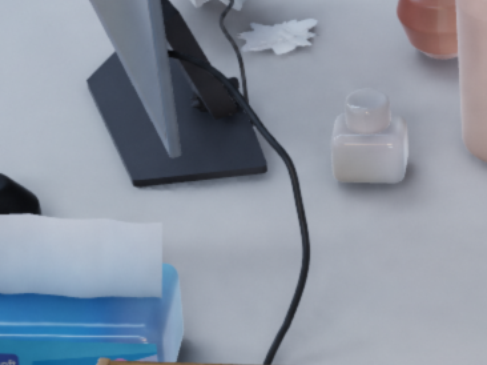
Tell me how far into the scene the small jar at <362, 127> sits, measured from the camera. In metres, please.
2.25

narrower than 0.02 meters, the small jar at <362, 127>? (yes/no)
No.

